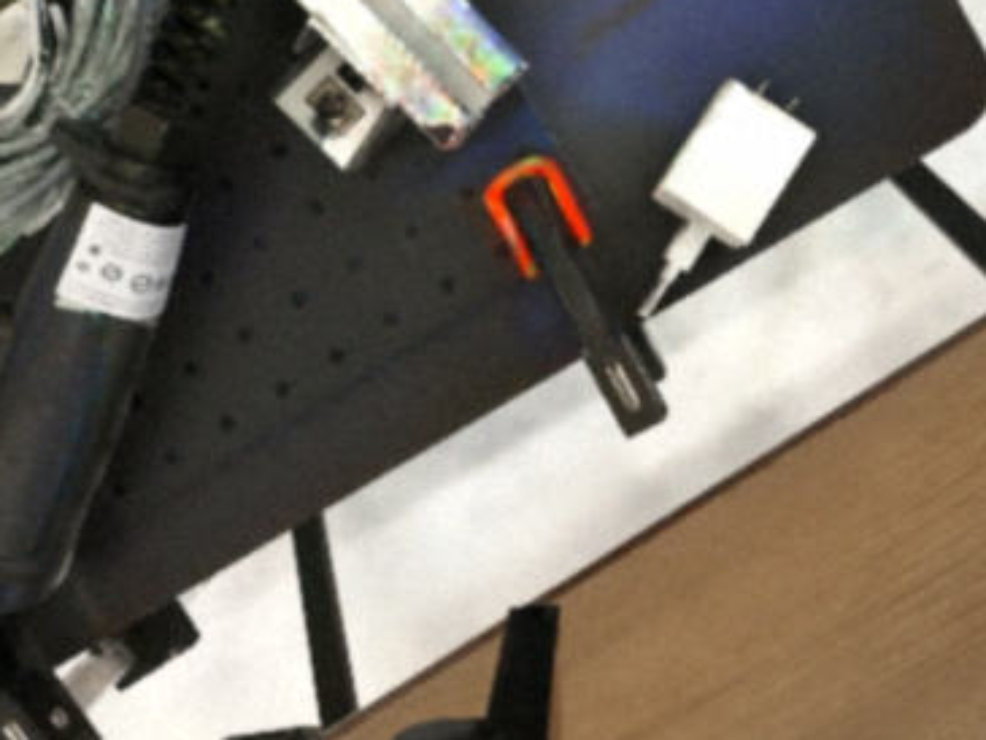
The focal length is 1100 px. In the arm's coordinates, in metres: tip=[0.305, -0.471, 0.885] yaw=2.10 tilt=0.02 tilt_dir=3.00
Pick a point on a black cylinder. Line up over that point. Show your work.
Black cylinder: pixel (20, 355)
Going straight down, the gripper lands at: (624, 215)
Error right in the image ≈ -0.224 m
Error up in the image ≈ 0.003 m
Image right, in the arm's axes = (cos(yaw), sin(yaw)) = (cos(2.10), sin(2.10)) = (-0.505, 0.863)
Image up, in the arm's axes = (-sin(yaw), cos(yaw)) = (-0.863, -0.505)
Move = error right × image right + error up × image up = -0.224 × (-0.505, 0.863) + 0.003 × (-0.863, -0.505) = (0.111, -0.195) m
New position = tip + move = (0.305, -0.471) + (0.111, -0.195) = (0.416, -0.666) m
Length of the move = √(0.111² + (-0.195)²) = 0.224 m
Lined up already (within 0.02 m)? 0.224 ≥ 0.02, so no
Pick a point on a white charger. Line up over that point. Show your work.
White charger: pixel (765, 141)
Going straight down, the gripper lands at: (624, 215)
Error right in the image ≈ 0.028 m
Error up in the image ≈ 0.073 m
Image right, in the arm's axes = (cos(yaw), sin(yaw)) = (cos(2.10), sin(2.10)) = (-0.505, 0.863)
Image up, in the arm's axes = (-sin(yaw), cos(yaw)) = (-0.863, -0.505)
Move = error right × image right + error up × image up = 0.028 × (-0.505, 0.863) + 0.073 × (-0.863, -0.505) = (-0.077, -0.013) m
New position = tip + move = (0.305, -0.471) + (-0.077, -0.013) = (0.228, -0.484) m
Length of the move = √((-0.077)² + (-0.013)²) = 0.078 m
Lined up already (within 0.02 m)? 0.078 ≥ 0.02, so no
